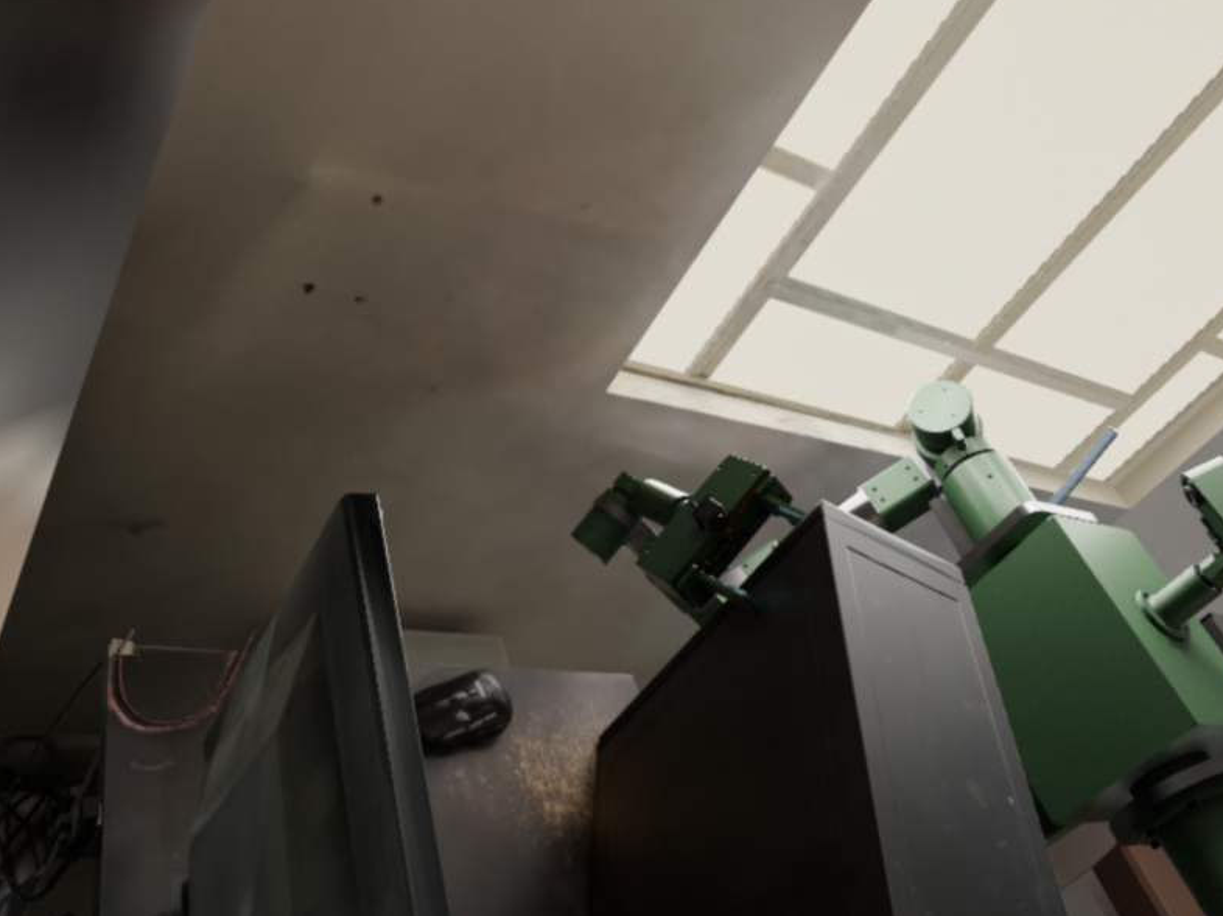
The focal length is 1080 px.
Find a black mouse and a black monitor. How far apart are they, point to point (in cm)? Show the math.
Black mouse: at (461, 697), depth ≈ 110.0 cm
Black monitor: at (315, 863), depth ≈ 61.3 cm
Difference across the image ≈ 2.4 cm
Depth difference = 110.0 - 61.3 = 48.7 cm
Straight-line distance = √(difference across the image² + depth difference²) = √(2.4² + 48.7²) = 48.8 cm
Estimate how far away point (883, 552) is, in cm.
98.8
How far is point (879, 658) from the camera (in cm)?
86.7
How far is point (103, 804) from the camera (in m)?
0.881
